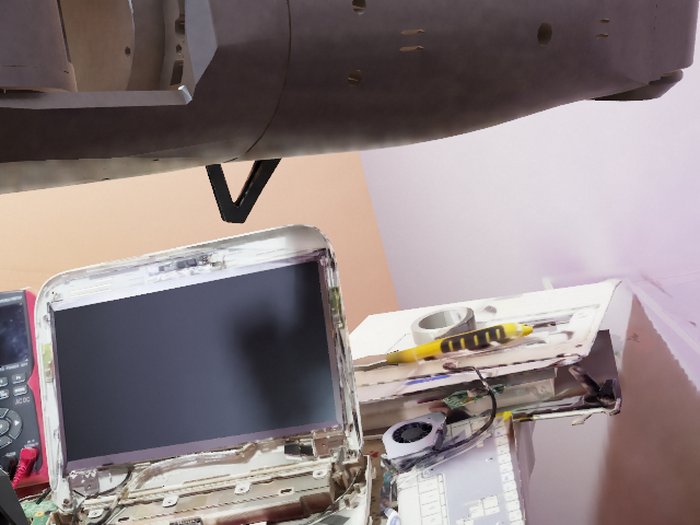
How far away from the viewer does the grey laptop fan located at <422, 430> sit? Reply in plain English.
Close to 1.43 m.

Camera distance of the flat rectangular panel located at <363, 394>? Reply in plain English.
It's about 1.49 m away.

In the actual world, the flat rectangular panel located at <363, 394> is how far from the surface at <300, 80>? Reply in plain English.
0.79 m or so.

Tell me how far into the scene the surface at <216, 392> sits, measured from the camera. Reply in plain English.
I'd estimate 1.45 m.

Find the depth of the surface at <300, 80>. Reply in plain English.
0.73 m or so.

